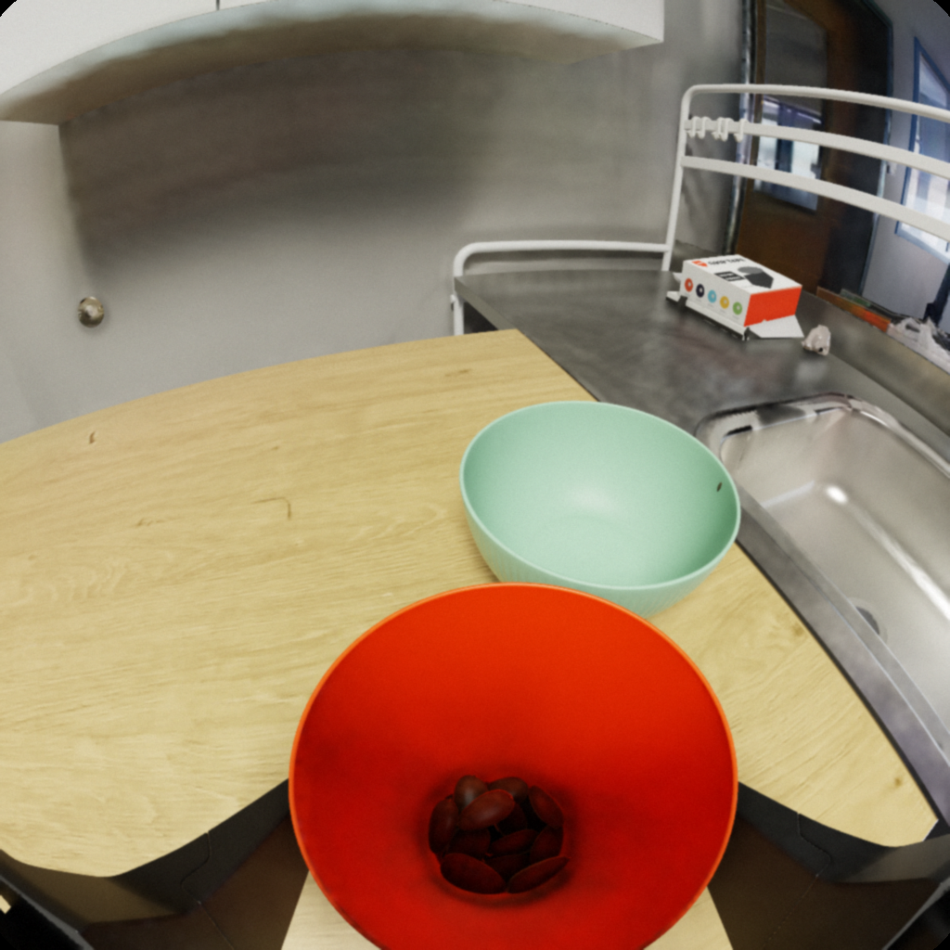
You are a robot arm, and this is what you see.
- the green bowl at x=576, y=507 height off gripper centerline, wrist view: Up by 0.033 meters
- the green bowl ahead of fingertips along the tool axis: 0.211 meters
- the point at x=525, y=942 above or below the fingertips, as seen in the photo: Below
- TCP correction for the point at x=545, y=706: Right by 0.015 meters; up by 0.000 meters
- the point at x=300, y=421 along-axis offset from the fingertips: 0.320 meters
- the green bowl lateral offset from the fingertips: Right by 0.060 meters
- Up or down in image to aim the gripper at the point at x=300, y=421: Up
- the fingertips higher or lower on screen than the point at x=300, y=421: Lower
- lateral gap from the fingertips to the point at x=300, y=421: Left by 0.168 meters
